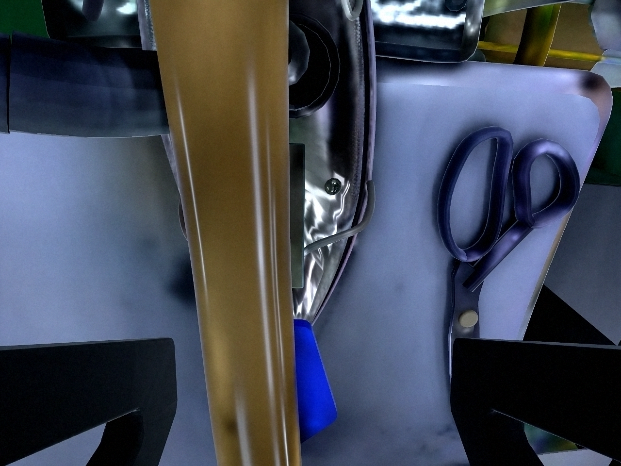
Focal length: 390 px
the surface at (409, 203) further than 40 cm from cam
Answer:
no
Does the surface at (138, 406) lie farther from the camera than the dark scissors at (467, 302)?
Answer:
no
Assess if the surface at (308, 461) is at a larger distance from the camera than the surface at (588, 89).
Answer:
yes
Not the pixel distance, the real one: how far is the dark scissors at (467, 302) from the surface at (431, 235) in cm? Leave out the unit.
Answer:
5.0
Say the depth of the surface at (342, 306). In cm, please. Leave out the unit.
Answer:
25.6
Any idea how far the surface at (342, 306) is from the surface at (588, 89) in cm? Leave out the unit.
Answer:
18.5
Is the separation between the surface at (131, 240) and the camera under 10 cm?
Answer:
no
